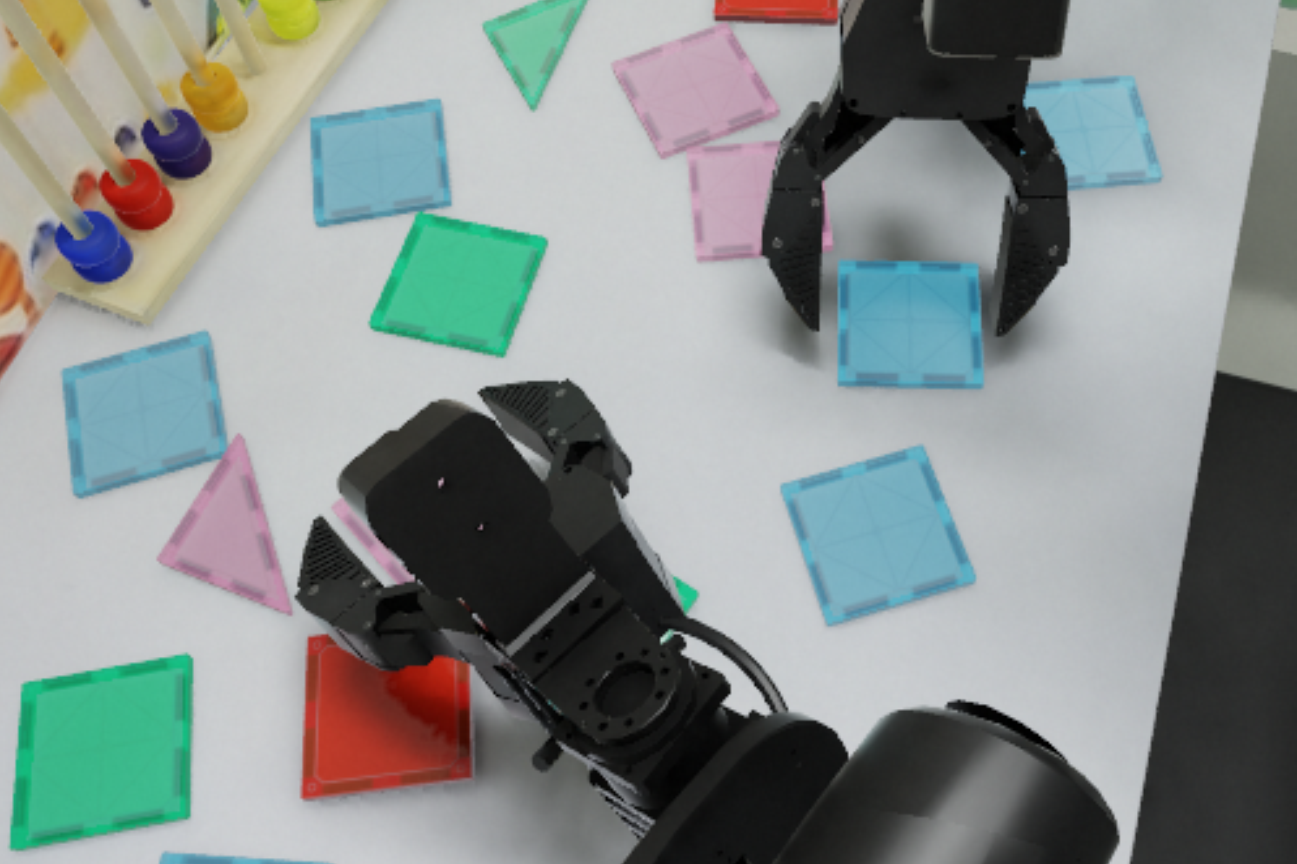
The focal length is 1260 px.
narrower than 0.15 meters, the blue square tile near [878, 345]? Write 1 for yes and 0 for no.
1

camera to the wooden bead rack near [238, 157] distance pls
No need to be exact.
0.70 meters

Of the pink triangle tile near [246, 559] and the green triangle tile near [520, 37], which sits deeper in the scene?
the green triangle tile

